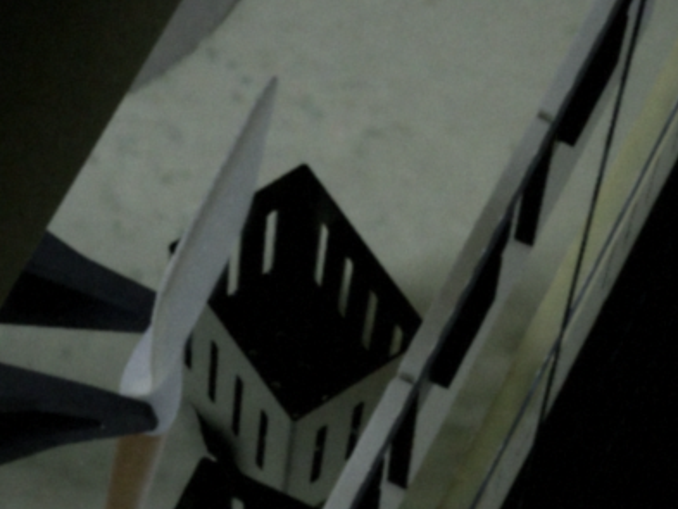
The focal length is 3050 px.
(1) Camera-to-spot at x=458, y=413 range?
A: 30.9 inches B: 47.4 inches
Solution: B
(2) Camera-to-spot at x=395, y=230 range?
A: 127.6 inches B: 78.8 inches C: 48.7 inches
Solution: C
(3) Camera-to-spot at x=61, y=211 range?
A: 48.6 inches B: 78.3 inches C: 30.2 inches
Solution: A
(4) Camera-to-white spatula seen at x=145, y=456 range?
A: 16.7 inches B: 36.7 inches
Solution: B
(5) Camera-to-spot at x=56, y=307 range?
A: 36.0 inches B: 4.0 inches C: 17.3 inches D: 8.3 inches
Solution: A
